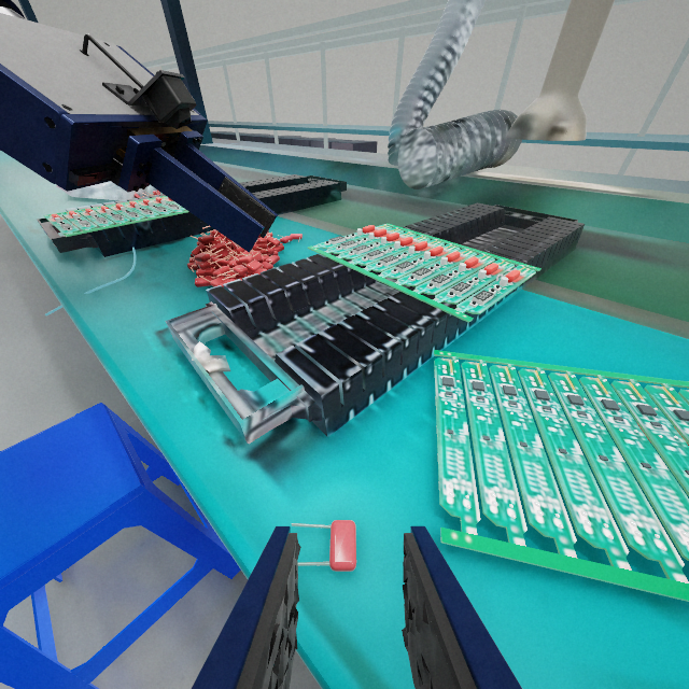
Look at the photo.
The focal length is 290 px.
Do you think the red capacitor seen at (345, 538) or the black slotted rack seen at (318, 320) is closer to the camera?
It's the red capacitor.
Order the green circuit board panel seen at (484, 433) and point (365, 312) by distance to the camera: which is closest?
The green circuit board panel seen at (484, 433), it seems.
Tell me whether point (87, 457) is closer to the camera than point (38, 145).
no
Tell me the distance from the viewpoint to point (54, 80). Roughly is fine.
17 cm.
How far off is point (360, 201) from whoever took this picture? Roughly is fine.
Roughly 57 cm from the viewpoint.
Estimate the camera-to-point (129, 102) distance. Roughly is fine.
20 cm.
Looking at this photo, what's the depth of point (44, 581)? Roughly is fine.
I'd estimate 38 cm.
